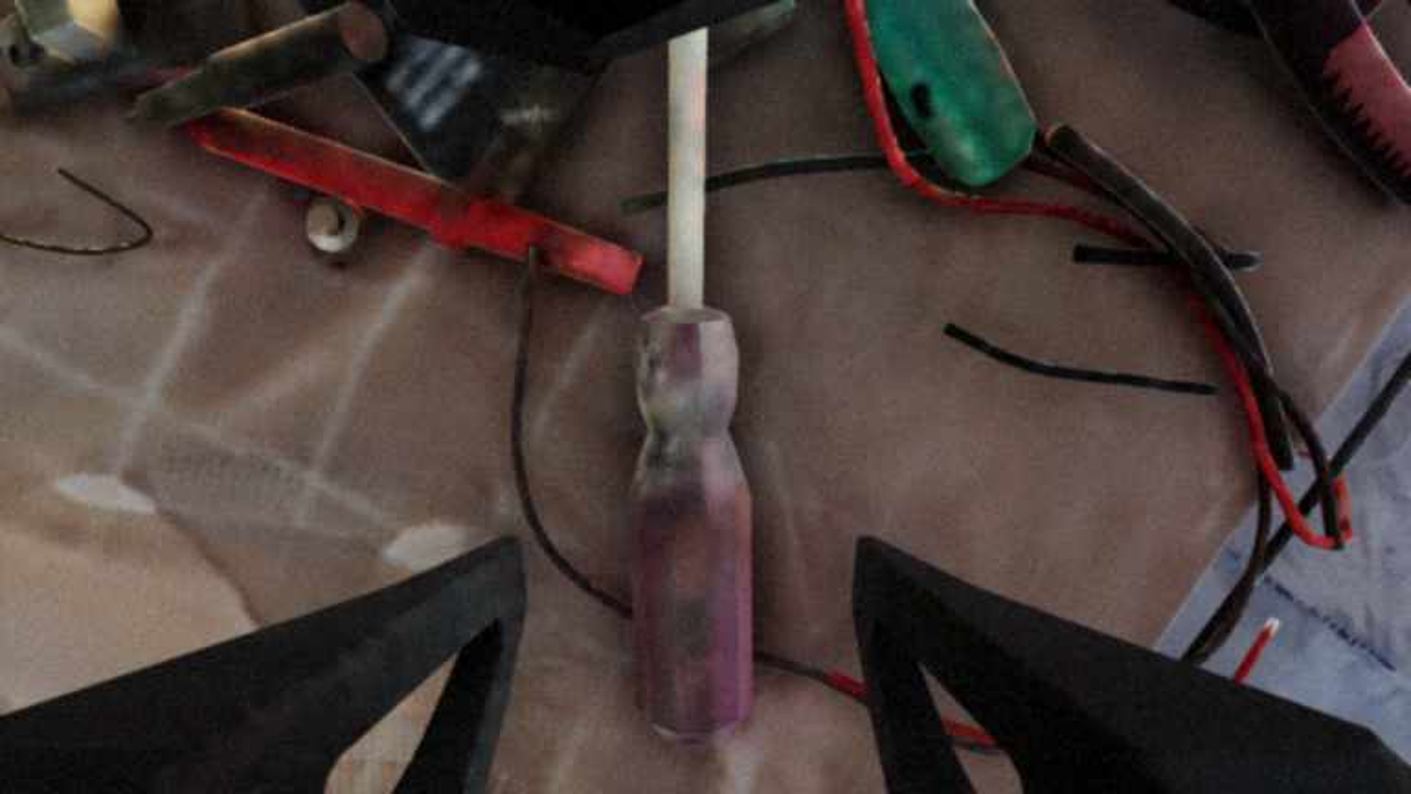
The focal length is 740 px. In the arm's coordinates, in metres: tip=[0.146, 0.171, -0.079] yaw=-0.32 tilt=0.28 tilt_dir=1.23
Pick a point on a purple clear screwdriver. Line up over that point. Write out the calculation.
Purple clear screwdriver: pixel (680, 346)
Where the gripper would land: (689, 563)
Gap right in the picture ≈ -0.001 m
Gap up in the picture ≈ 0.038 m
Picture right, in the arm's axes = (cos(yaw), sin(yaw)) = (cos(-0.32), sin(-0.32)) = (0.949, -0.315)
Picture up, in the arm's axes = (-sin(yaw), cos(yaw)) = (0.315, 0.949)
Move = gap right × picture right + gap up × picture up = -0.001 × (0.949, -0.315) + 0.038 × (0.315, 0.949) = (0.011, 0.036) m
New position = tip + move = (0.146, 0.171) + (0.011, 0.036) = (0.157, 0.207) m
Distance to move = √(0.011² + 0.036²) = 0.038 m
Already lined up (within 0.02 m)? 0.038 ≥ 0.02, so no
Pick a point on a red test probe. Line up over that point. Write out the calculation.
Red test probe: pixel (456, 208)
Where the gripper would land: (689, 563)
Gap right in the picture ≈ -0.044 m
Gap up in the picture ≈ 0.063 m
Picture right, in the arm's axes = (cos(yaw), sin(yaw)) = (cos(-0.32), sin(-0.32)) = (0.949, -0.315)
Picture up, in the arm's axes = (-sin(yaw), cos(yaw)) = (0.315, 0.949)
Move = gap right × picture right + gap up × picture up = -0.044 × (0.949, -0.315) + 0.063 × (0.315, 0.949) = (-0.022, 0.074) m
New position = tip + move = (0.146, 0.171) + (-0.022, 0.074) = (0.124, 0.245) m
Distance to move = √((-0.022)² + 0.074²) = 0.077 m
Already lined up (within 0.02 m)? 0.077 ≥ 0.02, so no
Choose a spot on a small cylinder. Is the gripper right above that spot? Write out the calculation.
Small cylinder: pixel (322, 217)
Where the gripper would land: (689, 563)
Gap right in the picture ≈ -0.070 m
Gap up in the picture ≈ 0.062 m
Picture right, in the arm's axes = (cos(yaw), sin(yaw)) = (cos(-0.32), sin(-0.32)) = (0.949, -0.315)
Picture up, in the arm's axes = (-sin(yaw), cos(yaw)) = (0.315, 0.949)
Move = gap right × picture right + gap up × picture up = -0.070 × (0.949, -0.315) + 0.062 × (0.315, 0.949) = (-0.047, 0.081) m
New position = tip + move = (0.146, 0.171) + (-0.047, 0.081) = (0.099, 0.252) m
Distance to move = √((-0.047)² + 0.081²) = 0.094 m
Lined up (within 0.02 m)? 0.094 ≥ 0.02, so no
